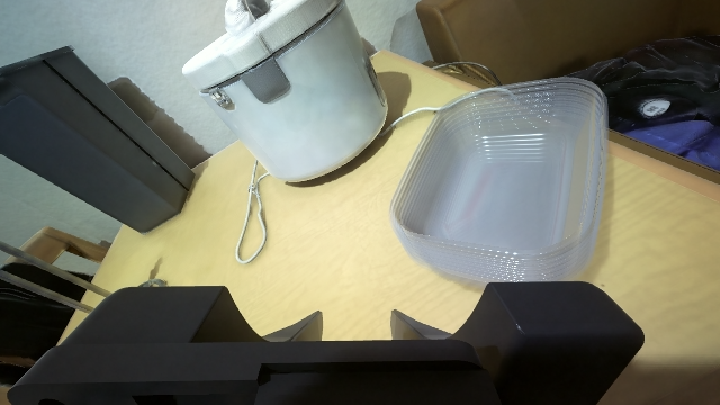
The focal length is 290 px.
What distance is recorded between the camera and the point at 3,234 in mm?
831

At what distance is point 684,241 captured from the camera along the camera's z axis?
222 millimetres

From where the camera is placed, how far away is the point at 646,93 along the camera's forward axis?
539mm

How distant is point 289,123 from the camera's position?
0.402m

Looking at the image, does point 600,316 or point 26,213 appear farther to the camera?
point 26,213

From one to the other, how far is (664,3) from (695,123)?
1.791 feet

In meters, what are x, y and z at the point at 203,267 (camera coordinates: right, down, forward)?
(-0.267, 0.110, 0.488)

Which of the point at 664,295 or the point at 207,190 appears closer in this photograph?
the point at 664,295

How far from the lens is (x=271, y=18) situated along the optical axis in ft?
1.085

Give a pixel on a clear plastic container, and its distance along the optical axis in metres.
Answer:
[498, 138], 0.324 metres

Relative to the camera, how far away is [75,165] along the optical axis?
0.551m

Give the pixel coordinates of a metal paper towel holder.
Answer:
(60, 271)

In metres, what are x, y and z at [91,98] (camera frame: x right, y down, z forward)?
(-0.552, -0.214, 0.589)

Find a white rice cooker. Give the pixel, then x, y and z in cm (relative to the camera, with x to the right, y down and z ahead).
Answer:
(314, 134), at (-6.6, -9.9, 41.8)

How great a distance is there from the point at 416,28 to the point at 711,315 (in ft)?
2.942

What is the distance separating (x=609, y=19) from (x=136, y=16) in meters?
1.123

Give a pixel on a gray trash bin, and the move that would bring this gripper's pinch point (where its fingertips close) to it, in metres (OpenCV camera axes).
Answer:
(116, 171), offset (-0.489, -0.124, 0.422)

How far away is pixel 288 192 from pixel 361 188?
0.522 ft

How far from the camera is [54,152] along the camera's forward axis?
52.7cm

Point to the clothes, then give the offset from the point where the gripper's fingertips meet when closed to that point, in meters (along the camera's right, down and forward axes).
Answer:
[660, 52], offset (0.668, -0.394, 0.480)

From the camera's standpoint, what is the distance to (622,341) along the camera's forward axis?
0.043 metres

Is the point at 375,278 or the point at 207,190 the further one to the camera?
the point at 207,190
